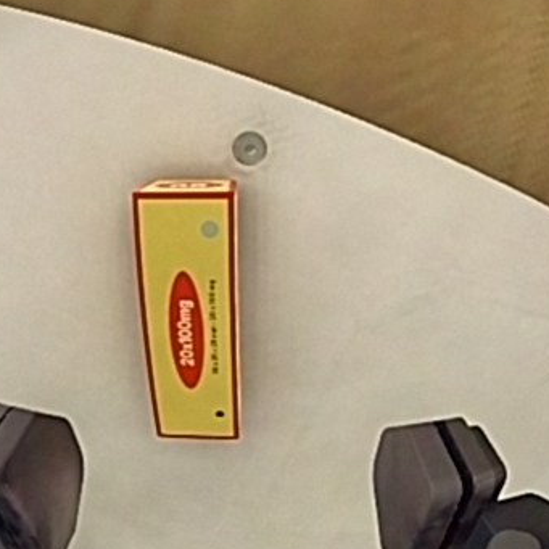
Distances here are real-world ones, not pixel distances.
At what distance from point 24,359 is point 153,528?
0.111m

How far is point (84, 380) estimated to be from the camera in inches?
5.88

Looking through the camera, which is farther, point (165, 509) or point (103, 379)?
point (165, 509)

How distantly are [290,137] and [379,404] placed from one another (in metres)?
0.111

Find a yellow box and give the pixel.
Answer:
[182,366]

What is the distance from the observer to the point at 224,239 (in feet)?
0.350

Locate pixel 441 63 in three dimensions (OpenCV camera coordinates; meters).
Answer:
(0.066, -0.078, 0.135)

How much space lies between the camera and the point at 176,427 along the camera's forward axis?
0.127 m

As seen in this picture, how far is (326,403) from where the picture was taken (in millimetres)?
159

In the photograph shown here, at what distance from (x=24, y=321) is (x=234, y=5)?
14.3cm

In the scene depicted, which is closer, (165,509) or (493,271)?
(493,271)

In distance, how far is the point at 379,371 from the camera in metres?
0.156

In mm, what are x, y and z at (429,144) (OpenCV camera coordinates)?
(60, -48, 145)

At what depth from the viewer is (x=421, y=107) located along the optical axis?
140 mm

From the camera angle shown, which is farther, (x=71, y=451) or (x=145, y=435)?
(x=145, y=435)

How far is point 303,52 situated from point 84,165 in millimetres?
86

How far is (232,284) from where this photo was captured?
0.111 meters

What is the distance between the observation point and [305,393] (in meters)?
0.157
